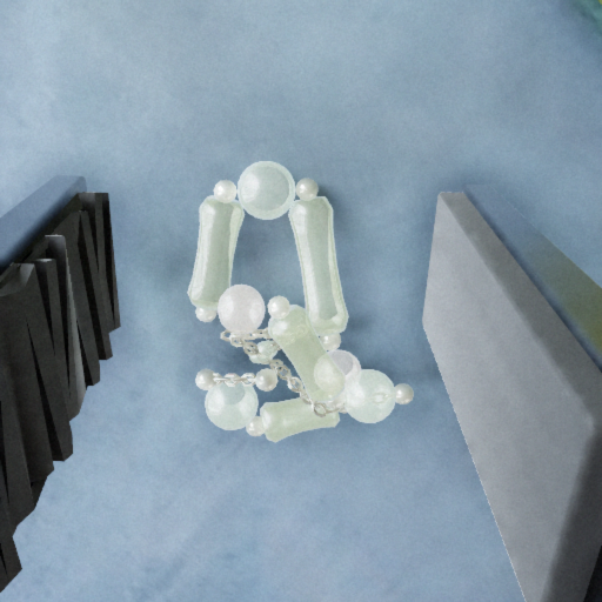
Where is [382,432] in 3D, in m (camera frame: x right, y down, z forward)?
(0.013, 0.021, 0.105)

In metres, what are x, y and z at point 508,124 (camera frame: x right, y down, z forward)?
(0.028, -0.024, 0.090)

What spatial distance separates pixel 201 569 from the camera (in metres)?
0.113

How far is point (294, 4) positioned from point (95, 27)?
0.026 metres

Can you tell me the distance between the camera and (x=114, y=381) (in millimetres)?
102

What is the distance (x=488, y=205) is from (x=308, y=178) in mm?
26

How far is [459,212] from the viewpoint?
75 millimetres

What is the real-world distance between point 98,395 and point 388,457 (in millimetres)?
47

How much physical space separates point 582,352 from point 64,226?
1.95 inches

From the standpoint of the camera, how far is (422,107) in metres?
0.090

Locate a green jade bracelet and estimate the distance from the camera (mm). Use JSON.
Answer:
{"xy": [369, 400], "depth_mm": 94}

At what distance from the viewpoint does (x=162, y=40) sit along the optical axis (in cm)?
8.8

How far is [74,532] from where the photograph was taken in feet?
0.362

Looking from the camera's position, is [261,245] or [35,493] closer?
[35,493]

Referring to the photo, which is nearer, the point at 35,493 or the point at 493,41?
the point at 35,493

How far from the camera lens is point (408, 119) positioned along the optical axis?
3.55 inches

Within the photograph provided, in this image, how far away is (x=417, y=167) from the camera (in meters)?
0.092
